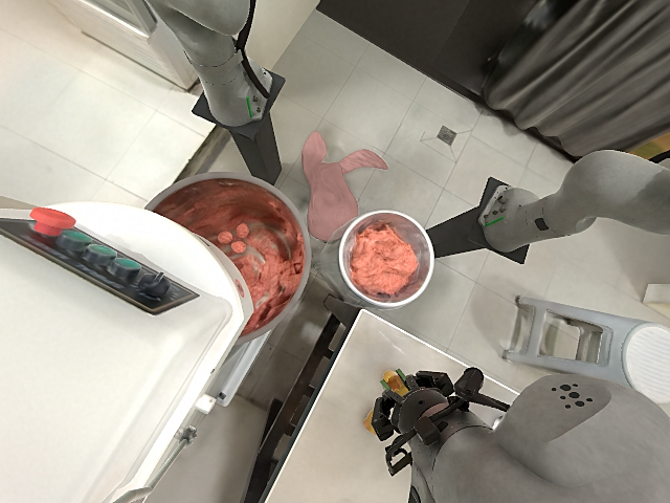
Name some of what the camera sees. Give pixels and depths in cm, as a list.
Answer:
- black dial (155,281): 30.1 cm
- pink cloth (327,205): 133.7 cm
- green button (130,270): 30.5 cm
- pink ground meat (384,257): 76.5 cm

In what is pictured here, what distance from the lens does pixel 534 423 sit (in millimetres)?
189

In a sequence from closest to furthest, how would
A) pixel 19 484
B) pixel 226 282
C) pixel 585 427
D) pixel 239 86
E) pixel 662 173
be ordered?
1. pixel 585 427
2. pixel 19 484
3. pixel 226 282
4. pixel 662 173
5. pixel 239 86

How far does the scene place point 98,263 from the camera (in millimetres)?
301

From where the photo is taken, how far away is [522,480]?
0.559ft

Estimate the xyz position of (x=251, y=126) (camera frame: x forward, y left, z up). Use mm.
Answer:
(765, 257, 386)

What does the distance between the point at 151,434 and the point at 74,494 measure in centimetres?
11.2

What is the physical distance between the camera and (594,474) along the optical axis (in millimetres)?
156

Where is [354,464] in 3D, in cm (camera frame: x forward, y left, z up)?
(45.2, -3.5, -38.8)

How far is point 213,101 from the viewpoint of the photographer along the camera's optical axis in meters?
0.686

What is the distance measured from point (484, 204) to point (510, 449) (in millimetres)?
786

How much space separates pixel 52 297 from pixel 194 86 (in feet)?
4.492

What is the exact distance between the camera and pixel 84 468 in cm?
23.1

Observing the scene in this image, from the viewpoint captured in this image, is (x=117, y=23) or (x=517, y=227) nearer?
(x=517, y=227)

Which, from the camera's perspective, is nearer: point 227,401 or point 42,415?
point 42,415

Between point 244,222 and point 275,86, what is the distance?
1.562 ft

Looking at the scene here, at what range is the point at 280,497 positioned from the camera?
1.418 ft

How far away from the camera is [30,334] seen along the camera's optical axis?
0.236 metres
